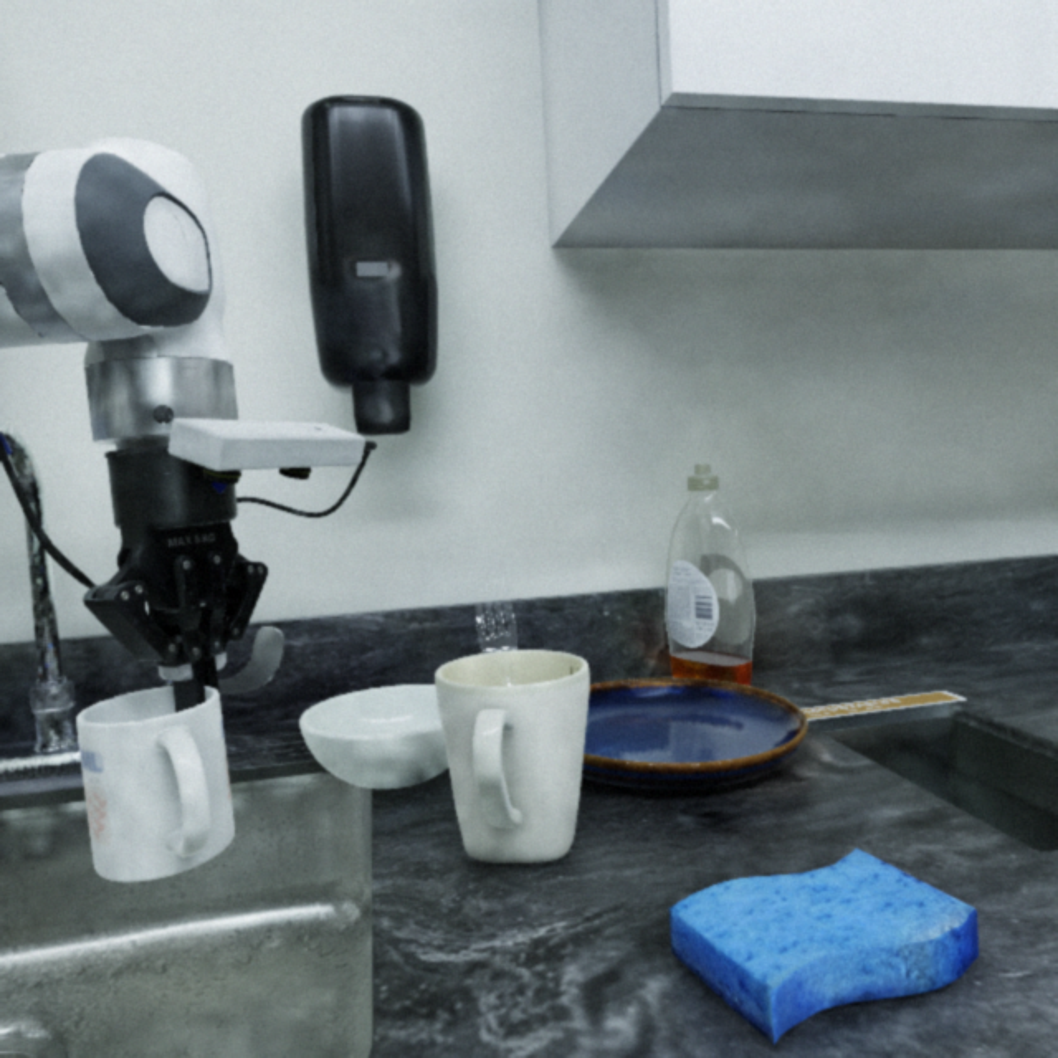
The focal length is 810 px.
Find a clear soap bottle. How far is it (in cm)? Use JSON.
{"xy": [696, 579], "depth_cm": 78.2}
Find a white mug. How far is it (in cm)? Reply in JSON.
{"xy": [152, 810], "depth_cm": 46.9}
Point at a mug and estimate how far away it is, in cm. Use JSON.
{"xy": [506, 752], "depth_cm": 45.2}
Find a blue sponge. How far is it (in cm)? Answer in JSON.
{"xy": [888, 951], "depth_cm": 33.2}
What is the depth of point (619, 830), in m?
0.508
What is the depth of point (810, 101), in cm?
52.1
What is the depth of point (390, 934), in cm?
40.5
